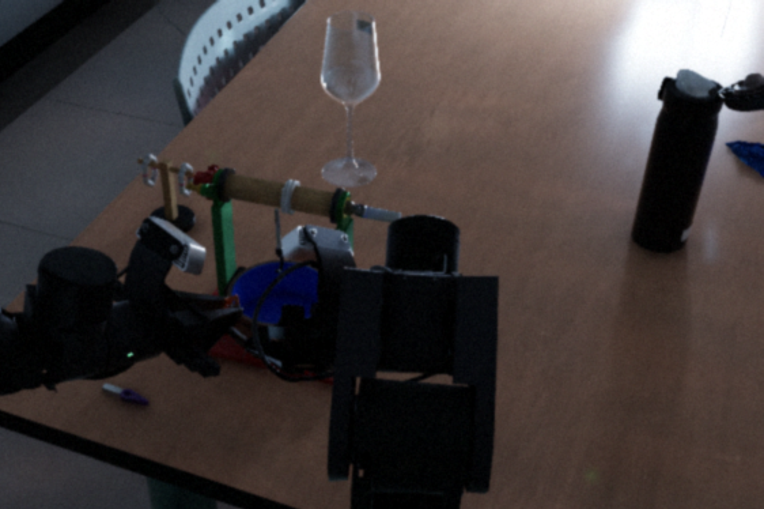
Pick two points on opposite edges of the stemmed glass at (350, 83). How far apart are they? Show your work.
True span: about 23.2 cm
Endpoints: (350, 10), (350, 187)
Apparent span = 187 - 10 = 177 px
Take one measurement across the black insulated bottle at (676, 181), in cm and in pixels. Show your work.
True span: about 6.5 cm
Endpoints: (644, 173), (701, 187)
Apparent span = sqrt((701 - 644)^2 + (187 - 173)^2) = 59 px
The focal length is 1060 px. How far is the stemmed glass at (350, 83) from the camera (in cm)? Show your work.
Depth = focal length * true span / apparent span = 1060 * 23.2 / 177 = 138.9 cm
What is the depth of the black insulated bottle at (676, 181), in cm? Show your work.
Depth = focal length * true span / apparent span = 1060 * 6.5 / 59 = 116.8 cm
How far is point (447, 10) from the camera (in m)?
1.844
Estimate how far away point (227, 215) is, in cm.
115.6
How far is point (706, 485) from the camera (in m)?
1.013
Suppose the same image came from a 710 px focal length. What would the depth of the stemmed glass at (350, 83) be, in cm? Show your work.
Depth = focal length * true span / apparent span = 710 * 23.2 / 177 = 93.1 cm
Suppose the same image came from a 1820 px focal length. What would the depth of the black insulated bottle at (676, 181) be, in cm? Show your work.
Depth = focal length * true span / apparent span = 1820 * 6.5 / 59 = 200.5 cm
